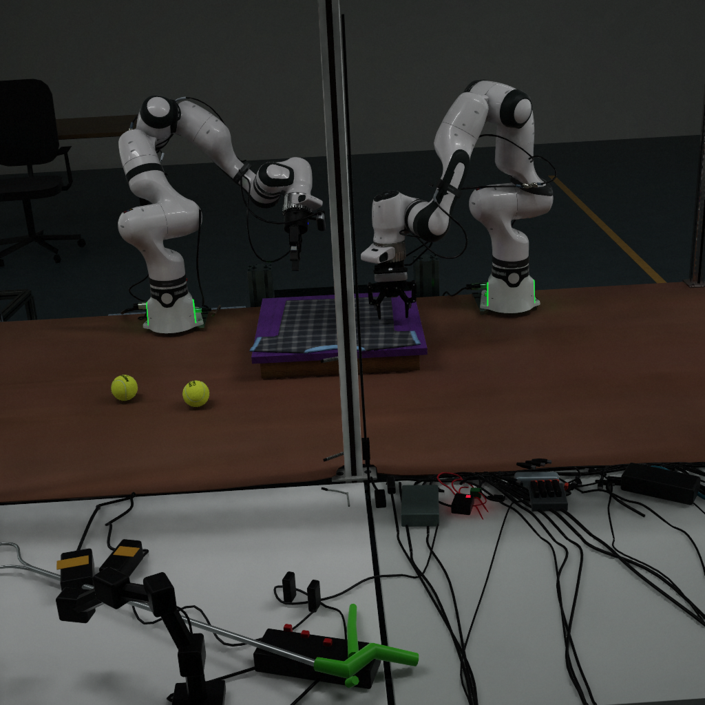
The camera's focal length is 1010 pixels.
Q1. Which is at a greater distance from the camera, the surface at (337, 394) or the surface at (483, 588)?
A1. surface at (337, 394)

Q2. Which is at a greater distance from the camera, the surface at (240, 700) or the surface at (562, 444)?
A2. surface at (562, 444)

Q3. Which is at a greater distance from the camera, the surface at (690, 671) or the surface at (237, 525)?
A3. surface at (237, 525)

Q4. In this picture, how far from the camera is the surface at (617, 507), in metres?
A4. 2.09

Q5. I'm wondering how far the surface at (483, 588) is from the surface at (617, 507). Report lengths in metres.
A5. 0.41

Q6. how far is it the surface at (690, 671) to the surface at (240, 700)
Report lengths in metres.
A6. 0.72

